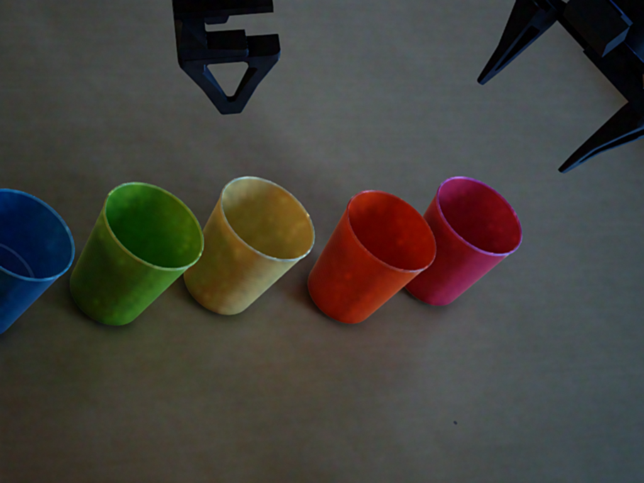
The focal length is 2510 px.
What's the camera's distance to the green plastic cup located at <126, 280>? Roughly 5.6 feet
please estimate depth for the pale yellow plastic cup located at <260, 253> Roughly 5.7 feet
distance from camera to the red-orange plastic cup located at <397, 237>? Roughly 6.2 feet
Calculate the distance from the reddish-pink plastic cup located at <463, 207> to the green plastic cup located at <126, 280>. Roughly 1.1 feet
